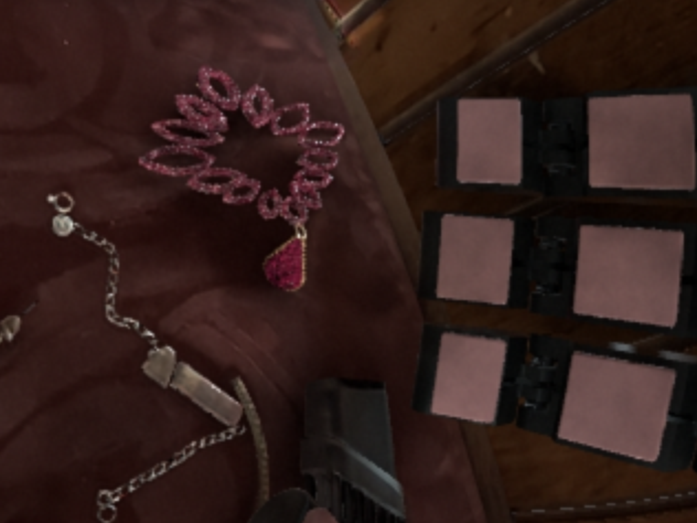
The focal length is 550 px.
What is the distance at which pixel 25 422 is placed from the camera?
102 millimetres

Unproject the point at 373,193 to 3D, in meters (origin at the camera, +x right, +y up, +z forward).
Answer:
(0.010, 0.027, 0.214)

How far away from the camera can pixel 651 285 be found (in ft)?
0.414

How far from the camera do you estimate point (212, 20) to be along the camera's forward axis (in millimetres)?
187

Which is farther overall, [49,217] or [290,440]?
[290,440]

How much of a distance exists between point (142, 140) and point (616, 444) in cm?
15.5

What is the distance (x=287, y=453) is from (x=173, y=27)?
145 millimetres

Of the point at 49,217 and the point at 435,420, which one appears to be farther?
the point at 435,420

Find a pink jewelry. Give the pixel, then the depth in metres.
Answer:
[292, 279], 0.157 metres

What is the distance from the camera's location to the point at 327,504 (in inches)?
5.42

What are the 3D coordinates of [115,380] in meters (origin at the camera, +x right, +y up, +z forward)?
(-0.055, -0.029, 0.121)

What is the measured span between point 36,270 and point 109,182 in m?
0.033

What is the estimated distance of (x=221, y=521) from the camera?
0.127 metres

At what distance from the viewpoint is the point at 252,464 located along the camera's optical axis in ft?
0.455

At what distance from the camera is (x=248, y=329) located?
0.152m

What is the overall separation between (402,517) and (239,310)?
0.077m

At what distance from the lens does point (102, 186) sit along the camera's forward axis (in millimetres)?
135
